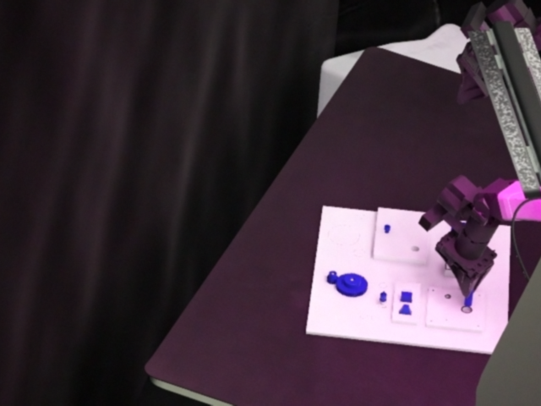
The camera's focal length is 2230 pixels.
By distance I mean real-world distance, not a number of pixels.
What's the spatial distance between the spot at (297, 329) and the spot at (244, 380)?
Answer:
0.18 metres
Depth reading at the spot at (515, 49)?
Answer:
3.85 metres
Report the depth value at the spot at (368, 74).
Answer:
4.94 metres
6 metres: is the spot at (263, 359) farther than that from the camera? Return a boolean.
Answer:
false
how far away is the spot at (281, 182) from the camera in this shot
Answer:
4.63 metres
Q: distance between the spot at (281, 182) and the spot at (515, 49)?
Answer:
0.90 metres
